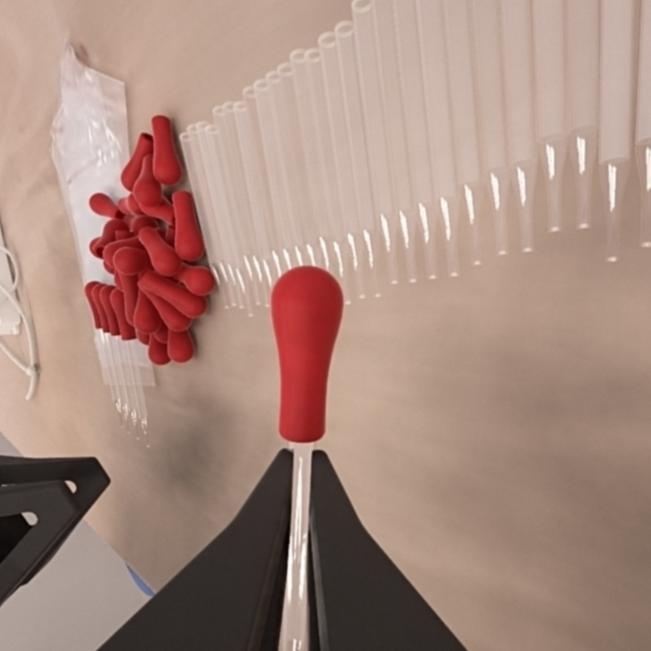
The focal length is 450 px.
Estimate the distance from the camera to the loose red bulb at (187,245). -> 9.7 in.
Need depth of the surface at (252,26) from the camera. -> 8.3 in.
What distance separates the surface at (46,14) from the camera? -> 15.5 in.
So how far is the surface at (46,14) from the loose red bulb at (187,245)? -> 11.8 in.
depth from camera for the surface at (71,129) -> 14.8 in.
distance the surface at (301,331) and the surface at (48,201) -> 18.3 in.
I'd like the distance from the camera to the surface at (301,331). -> 3.5 in.
